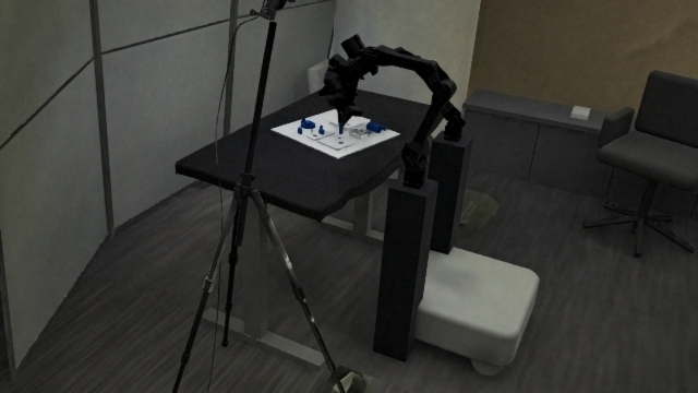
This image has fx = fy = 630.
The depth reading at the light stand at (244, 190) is 1.86m.
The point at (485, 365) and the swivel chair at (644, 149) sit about 1.63m from each other.
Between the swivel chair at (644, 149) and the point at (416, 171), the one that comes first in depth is the point at (416, 171).
